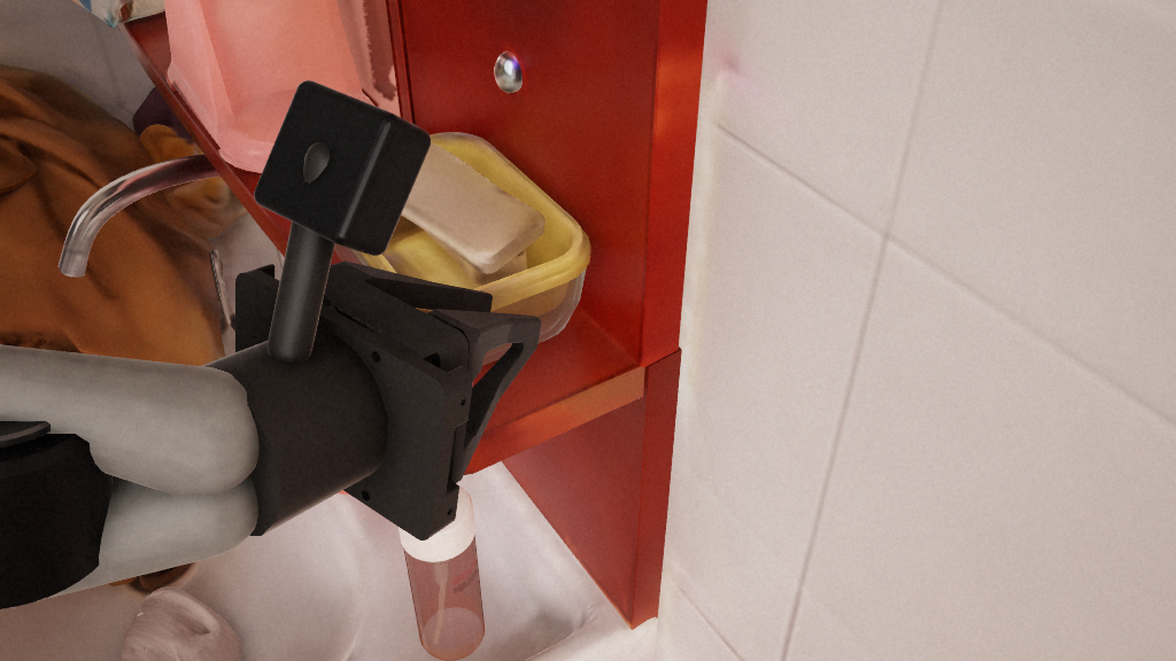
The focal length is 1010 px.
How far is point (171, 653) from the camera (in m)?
0.77
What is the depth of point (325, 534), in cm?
78.4
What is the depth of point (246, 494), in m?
0.31
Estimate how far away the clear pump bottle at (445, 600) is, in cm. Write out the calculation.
Physical size ~ 4.2 cm
Opposite edges: (414, 606), (480, 594)
Size in the image = sqrt((480 - 414)**2 + (606 - 594)**2) = 67 px
Distance from the camera = focal length * physical size / size in the image = 1010 * 4.2 / 67 = 63.3 cm
